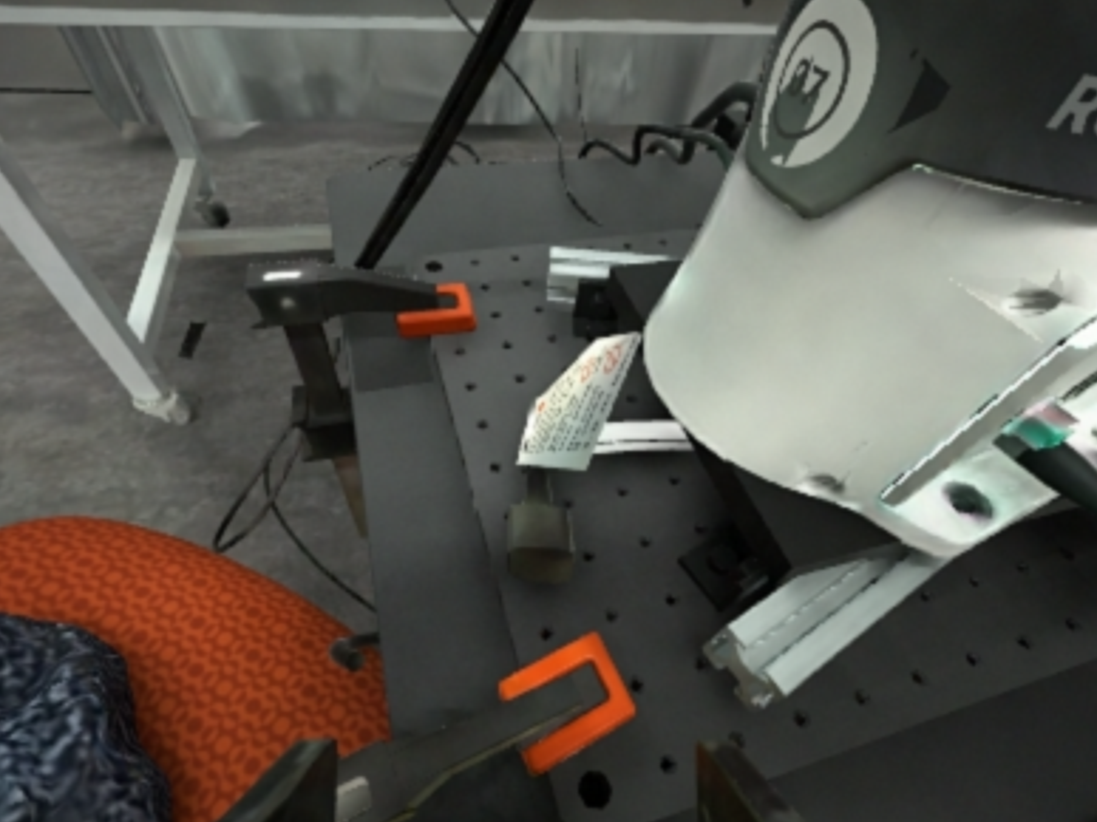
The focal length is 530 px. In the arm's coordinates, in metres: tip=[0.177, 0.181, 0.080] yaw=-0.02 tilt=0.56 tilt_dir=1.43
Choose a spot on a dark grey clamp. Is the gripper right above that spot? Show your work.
Dark grey clamp: at (576, 718)
Going straight down, the gripper lands at: (502, 806)
Error right in the picture ≈ 0.023 m
Error up in the picture ≈ 0.022 m
Picture right, in the arm's axes = (cos(yaw), sin(yaw)) = (cos(-0.02), sin(-0.02)) = (1.000, -0.020)
Picture up, in the arm's axes = (-sin(yaw), cos(yaw)) = (0.020, 1.000)
Move = error right × picture right + error up × picture up = 0.023 × (1.000, -0.020) + 0.022 × (0.020, 1.000) = (0.023, 0.022) m
New position = tip + move = (0.177, 0.181) + (0.023, 0.022) = (0.200, 0.203) m
Length of the move = √(0.023² + 0.022²) = 0.032 m
Lined up (within 0.02 m)? 0.032 ≥ 0.02, so no
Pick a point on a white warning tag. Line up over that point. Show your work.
White warning tag: at (585, 395)
Going straight down, the gripper lands at: (502, 806)
Error right in the picture ≈ 0.025 m
Error up in the picture ≈ 0.121 m
Picture right, in the arm's axes = (cos(yaw), sin(yaw)) = (cos(-0.02), sin(-0.02)) = (1.000, -0.020)
Picture up, in the arm's axes = (-sin(yaw), cos(yaw)) = (0.020, 1.000)
Move = error right × picture right + error up × picture up = 0.025 × (1.000, -0.020) + 0.121 × (0.020, 1.000) = (0.027, 0.120) m
New position = tip + move = (0.177, 0.181) + (0.027, 0.120) = (0.204, 0.301) m
Length of the move = √(0.027² + 0.120²) = 0.123 m
Already lined up (within 0.02 m)? 0.123 ≥ 0.02, so no
